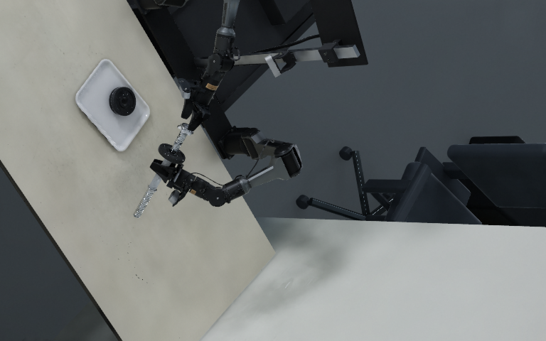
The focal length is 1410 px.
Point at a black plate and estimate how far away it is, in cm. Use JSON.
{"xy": [166, 147], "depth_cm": 446.9}
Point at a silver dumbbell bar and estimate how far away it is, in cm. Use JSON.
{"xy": [157, 177], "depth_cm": 448.9}
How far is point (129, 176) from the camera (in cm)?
461.8
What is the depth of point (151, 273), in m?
4.684
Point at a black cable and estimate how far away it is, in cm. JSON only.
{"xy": [294, 42], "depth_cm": 452.1}
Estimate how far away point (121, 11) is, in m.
4.593
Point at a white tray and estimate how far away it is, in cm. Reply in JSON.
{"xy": [94, 91], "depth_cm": 451.2}
